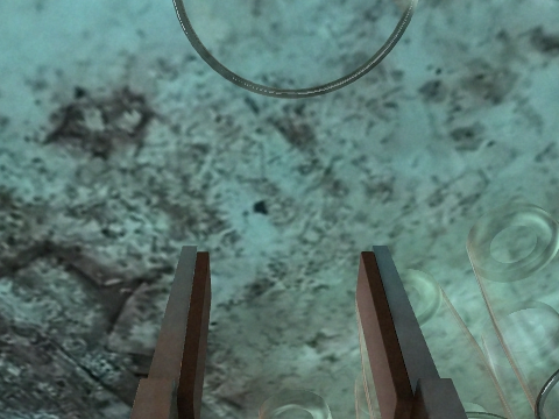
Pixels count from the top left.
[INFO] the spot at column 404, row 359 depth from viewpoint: 120 mm.
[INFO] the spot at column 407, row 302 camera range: 134 mm.
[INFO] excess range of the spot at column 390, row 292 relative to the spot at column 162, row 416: 36 mm.
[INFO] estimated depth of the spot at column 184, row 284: 137 mm.
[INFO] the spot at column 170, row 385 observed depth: 106 mm.
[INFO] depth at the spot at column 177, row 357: 118 mm.
